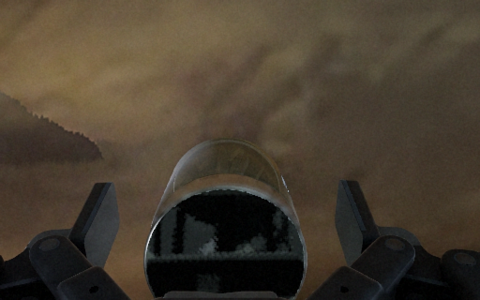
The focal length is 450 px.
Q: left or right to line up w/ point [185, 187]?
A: left
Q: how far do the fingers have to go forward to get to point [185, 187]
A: 0.7 cm
